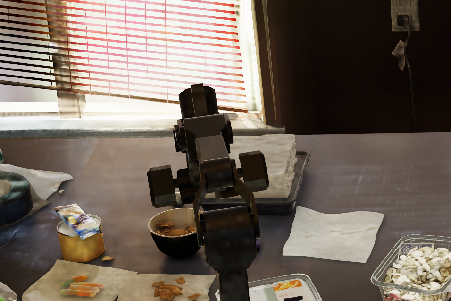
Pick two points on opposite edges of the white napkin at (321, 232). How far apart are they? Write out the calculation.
True size ~ 16.5 cm
Edge pixels: (291, 230), (375, 237)
Size in pixels = sqrt((375 - 291)**2 + (237 - 230)**2) = 84 px
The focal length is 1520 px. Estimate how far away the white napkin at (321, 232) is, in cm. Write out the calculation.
Depth = focal length * true size / size in pixels = 1520 * 16.5 / 84 = 298.6 cm
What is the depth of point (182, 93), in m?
2.305
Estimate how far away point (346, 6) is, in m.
3.662
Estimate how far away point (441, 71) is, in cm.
371.6
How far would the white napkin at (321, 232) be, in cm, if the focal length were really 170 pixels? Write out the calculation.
Depth = focal length * true size / size in pixels = 170 * 16.5 / 84 = 33.4 cm
